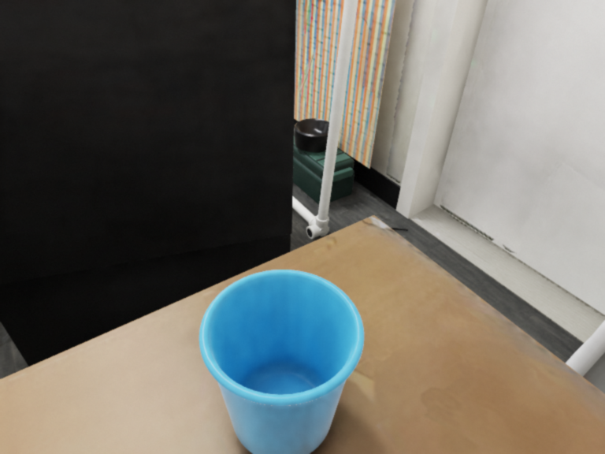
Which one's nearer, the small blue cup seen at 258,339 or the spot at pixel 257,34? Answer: the small blue cup seen at 258,339
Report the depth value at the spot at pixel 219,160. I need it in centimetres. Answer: about 63.0 centimeters
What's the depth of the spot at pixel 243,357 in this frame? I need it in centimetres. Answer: about 24.5 centimeters
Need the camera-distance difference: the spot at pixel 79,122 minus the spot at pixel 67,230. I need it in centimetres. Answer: about -8.6 centimeters
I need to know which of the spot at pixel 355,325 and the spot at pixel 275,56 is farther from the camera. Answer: the spot at pixel 275,56
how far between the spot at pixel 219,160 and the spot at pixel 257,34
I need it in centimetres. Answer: about 18.4 centimeters
